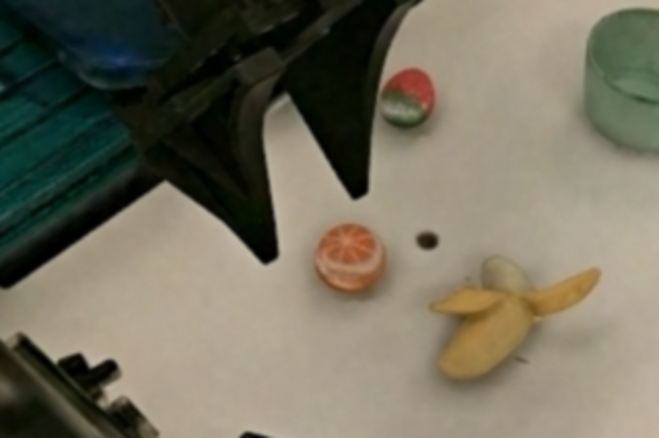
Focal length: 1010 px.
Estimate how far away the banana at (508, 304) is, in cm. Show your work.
Actual span ≈ 6.1 cm
Opposite edges: (481, 269), (528, 330)
Span in the image = √((528 − 481)² + (330 − 269)²) = 77 px
Depth = focal length × actual span / span in the image = 1010 × 6.1 / 77 = 80.0 cm
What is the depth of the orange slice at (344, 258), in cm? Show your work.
Actual span ≈ 5.6 cm
Opposite edges: (315, 258), (386, 258)
Span in the image = 386 − 315 = 71 px
Depth = focal length × actual span / span in the image = 1010 × 5.6 / 71 = 79.7 cm
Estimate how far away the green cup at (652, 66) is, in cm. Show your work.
Actual span ≈ 13.7 cm
Opposite edges: (652, 8), (652, 151)
Span in the image = 151 − 8 = 143 px
Depth = focal length × actual span / span in the image = 1010 × 13.7 / 143 = 96.8 cm
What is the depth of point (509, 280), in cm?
78.5
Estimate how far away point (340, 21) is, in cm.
48.1
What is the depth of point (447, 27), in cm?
102.6
